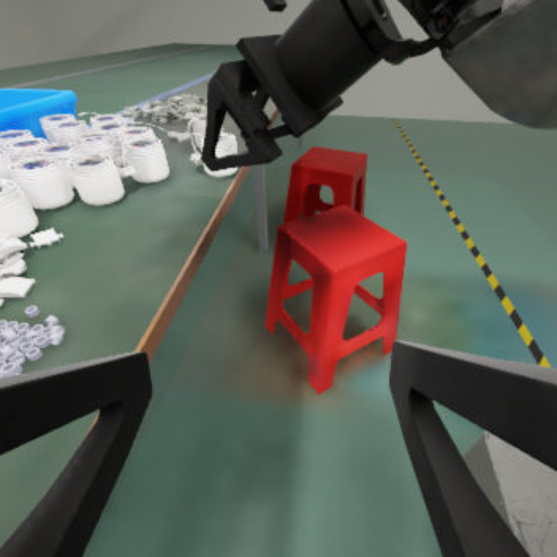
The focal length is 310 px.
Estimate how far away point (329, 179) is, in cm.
134.0
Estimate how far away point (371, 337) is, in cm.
106.7
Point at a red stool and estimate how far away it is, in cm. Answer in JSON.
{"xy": [326, 257], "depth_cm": 84.2}
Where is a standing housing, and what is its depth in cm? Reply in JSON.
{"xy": [141, 155], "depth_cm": 44.4}
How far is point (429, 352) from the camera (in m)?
0.064
